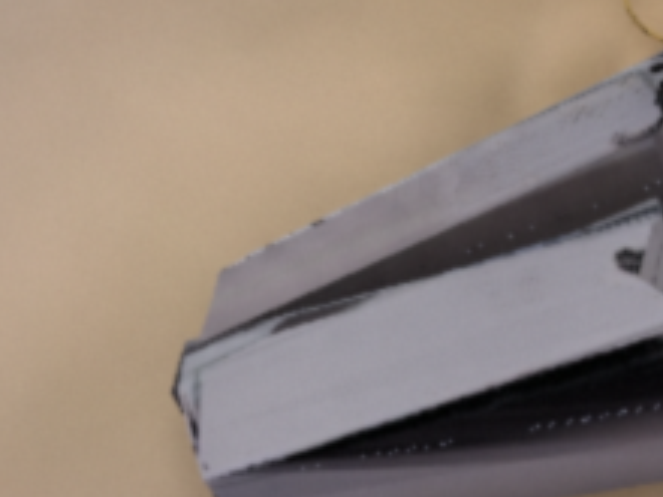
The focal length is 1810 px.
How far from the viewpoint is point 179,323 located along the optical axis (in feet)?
1.76

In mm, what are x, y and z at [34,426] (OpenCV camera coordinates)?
(-87, 52, 533)

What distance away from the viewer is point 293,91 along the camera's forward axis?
1.890 ft

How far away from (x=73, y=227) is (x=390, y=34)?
117mm

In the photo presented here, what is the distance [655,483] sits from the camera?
45.0cm

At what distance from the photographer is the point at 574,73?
538 mm

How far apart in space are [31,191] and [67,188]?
14 millimetres

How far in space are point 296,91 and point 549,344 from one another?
179mm

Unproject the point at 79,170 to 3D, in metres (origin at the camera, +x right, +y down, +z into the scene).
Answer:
(-0.082, -0.025, 0.590)

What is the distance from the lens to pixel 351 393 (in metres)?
0.44

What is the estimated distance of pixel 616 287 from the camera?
42.2 cm

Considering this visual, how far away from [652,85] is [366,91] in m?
0.14

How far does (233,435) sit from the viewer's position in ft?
1.49

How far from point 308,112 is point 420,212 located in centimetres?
11.6

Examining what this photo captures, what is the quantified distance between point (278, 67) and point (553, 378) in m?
0.20

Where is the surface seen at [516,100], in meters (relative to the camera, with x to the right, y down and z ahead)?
(0.055, -0.044, 0.540)

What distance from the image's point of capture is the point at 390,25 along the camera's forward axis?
578 mm

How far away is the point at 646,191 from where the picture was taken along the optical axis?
455 mm

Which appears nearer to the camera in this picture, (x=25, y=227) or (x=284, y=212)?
(x=284, y=212)
